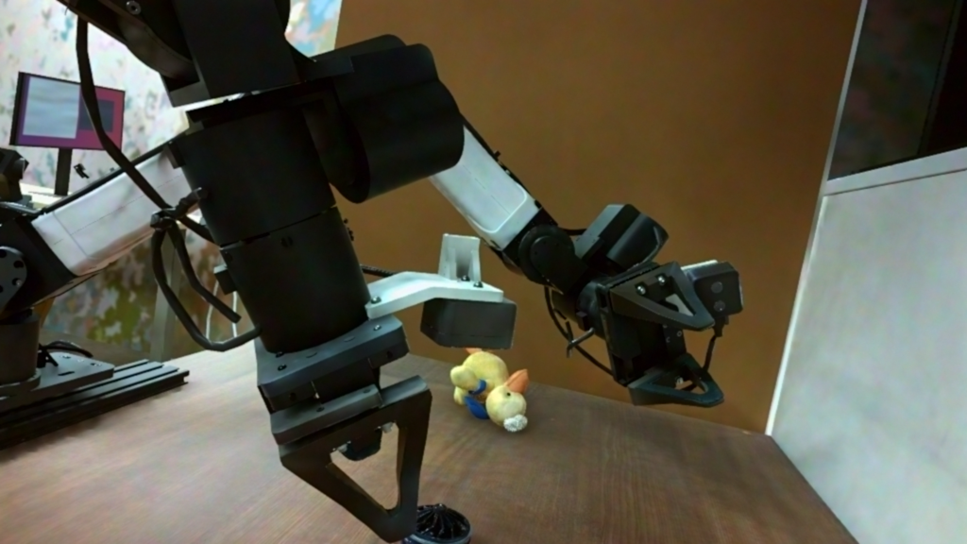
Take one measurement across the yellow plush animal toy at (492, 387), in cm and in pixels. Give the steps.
Real size ≈ 9.7 cm
Edges: (451, 370), (525, 400)
Apparent size = √((525 - 451)² + (400 - 370)²) = 80 px
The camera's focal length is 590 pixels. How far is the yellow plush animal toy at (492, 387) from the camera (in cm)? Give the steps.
Depth = focal length × real size / apparent size = 590 × 9.7 / 80 = 71.5 cm
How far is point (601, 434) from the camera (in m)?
0.752
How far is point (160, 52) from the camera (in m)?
0.231
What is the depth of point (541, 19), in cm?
75.7
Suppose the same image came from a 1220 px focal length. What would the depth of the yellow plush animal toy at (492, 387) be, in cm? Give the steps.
Depth = focal length × real size / apparent size = 1220 × 9.7 / 80 = 147.9 cm
